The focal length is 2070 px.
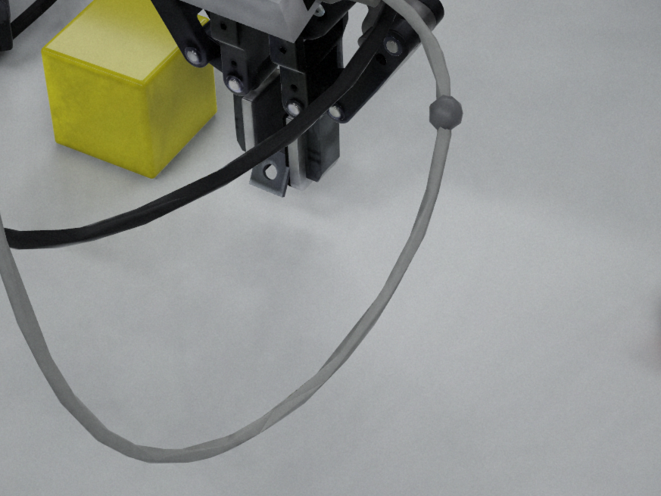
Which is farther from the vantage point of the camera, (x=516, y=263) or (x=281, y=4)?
(x=516, y=263)

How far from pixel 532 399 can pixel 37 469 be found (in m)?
0.178

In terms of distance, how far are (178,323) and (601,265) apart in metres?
0.163

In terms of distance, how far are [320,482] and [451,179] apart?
0.542 feet

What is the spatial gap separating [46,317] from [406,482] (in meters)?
0.158

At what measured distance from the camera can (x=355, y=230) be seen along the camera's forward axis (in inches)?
31.86

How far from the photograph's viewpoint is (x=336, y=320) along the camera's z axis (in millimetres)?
774

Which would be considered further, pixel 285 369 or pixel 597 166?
pixel 597 166

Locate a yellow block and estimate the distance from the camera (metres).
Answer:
(134, 95), 0.805 metres

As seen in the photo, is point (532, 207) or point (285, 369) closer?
point (285, 369)

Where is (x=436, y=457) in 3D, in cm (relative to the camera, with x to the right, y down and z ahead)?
(3.7, 7.3, 72.4)

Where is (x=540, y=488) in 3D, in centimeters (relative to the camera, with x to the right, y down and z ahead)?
(7.2, 8.3, 71.2)

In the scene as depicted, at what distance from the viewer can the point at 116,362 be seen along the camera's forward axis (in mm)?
761

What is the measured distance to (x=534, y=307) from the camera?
77.6 centimetres

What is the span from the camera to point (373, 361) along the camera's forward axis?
0.758 m

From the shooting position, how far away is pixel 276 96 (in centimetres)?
78.7

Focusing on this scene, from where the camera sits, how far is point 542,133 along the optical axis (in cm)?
84.9

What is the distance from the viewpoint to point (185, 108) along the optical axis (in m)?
0.836
